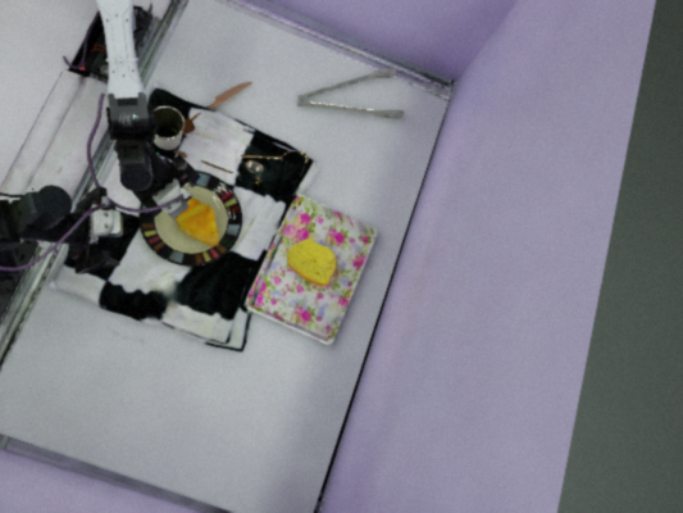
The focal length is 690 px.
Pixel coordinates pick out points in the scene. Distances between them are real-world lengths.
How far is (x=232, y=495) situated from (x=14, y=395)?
48.6cm

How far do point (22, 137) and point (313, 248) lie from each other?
68.2cm

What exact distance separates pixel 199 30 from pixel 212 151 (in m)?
0.33

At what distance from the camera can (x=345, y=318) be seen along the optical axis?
1593 millimetres

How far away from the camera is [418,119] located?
1.77 m

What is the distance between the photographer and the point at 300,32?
5.817 ft

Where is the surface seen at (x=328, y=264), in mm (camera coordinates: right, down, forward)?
(-29, 19, 1585)

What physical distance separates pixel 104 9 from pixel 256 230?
22.50 inches

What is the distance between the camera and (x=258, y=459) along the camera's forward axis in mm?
1473

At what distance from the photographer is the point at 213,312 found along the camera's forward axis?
151.4 centimetres

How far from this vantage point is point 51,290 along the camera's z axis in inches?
57.98

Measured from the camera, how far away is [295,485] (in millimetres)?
1475

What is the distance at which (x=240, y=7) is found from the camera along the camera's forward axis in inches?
69.10

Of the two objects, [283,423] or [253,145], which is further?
[253,145]

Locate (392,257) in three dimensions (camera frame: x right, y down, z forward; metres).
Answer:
(0.123, 0.002, 1.657)

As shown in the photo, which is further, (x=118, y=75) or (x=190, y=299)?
(x=190, y=299)

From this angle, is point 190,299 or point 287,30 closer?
point 190,299
